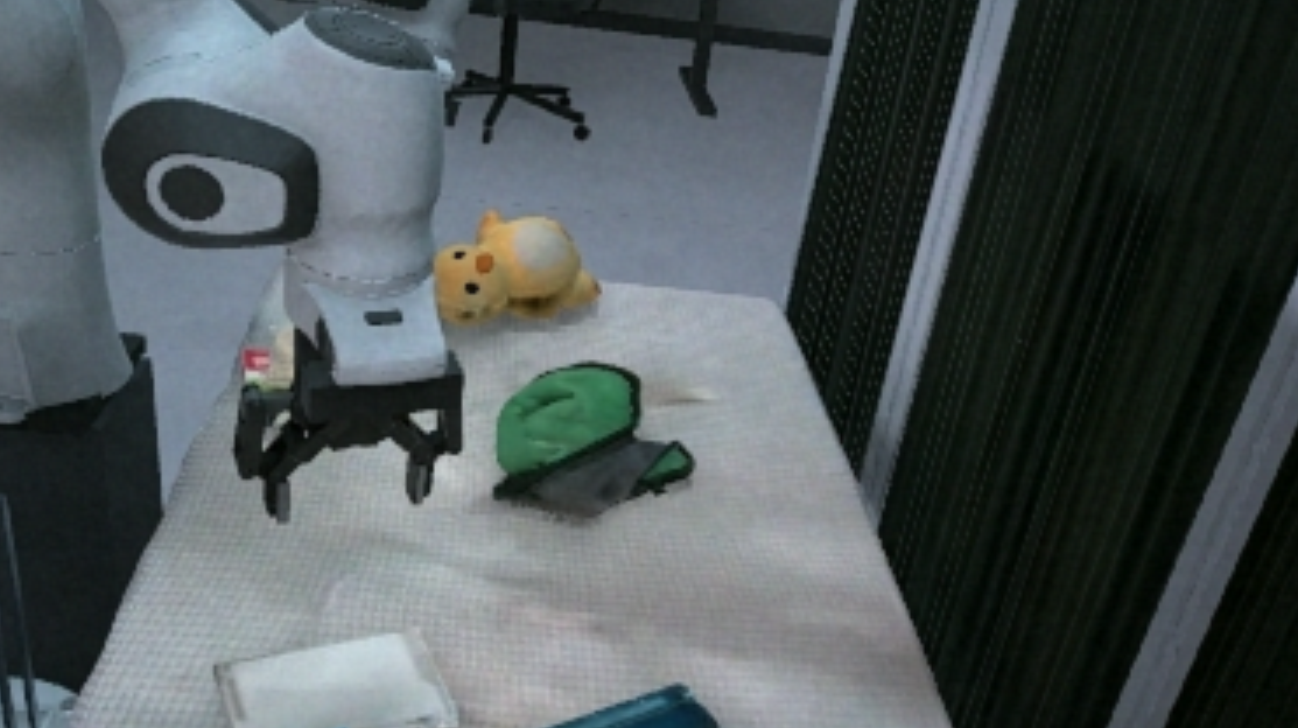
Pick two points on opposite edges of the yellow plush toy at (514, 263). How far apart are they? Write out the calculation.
Physical span ≈ 10.7 cm
Edge pixels: (510, 221), (520, 317)
Apparent span = sqrt((520 - 510)^2 + (317 - 221)^2) = 97 px
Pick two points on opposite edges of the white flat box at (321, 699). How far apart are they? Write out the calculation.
Physical span ≈ 14.1 cm
Edge pixels: (228, 718), (440, 677)
Apparent span = sqrt((440 - 228)^2 + (718 - 677)^2) = 216 px
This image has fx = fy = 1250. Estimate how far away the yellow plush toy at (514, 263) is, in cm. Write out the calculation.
Depth = focal length * physical span / apparent span = 1250 * 10.7 / 97 = 137.9 cm
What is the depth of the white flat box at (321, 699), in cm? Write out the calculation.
Depth = focal length * physical span / apparent span = 1250 * 14.1 / 216 = 81.6 cm
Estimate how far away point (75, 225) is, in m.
1.058
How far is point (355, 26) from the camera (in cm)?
66.6
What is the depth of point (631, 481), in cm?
113.9
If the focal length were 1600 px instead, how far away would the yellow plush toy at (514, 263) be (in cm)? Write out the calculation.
Depth = focal length * physical span / apparent span = 1600 * 10.7 / 97 = 176.5 cm
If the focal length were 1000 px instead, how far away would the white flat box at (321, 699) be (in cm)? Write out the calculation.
Depth = focal length * physical span / apparent span = 1000 * 14.1 / 216 = 65.3 cm
